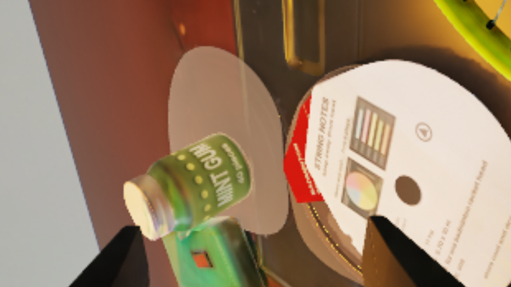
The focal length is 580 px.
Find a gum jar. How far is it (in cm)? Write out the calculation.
Pixel: (175, 197)
Edges: (131, 216), (246, 158)
Size in pixels = √((246 − 131)² + (216 − 158)²) = 129 px
True size ≈ 8.0 cm
Depth = focal length × true size ÷ size in pixels = 580 × 8.0 ÷ 129 = 36.0 cm
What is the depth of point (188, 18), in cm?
36.3
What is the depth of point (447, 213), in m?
0.248
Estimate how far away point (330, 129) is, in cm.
28.5
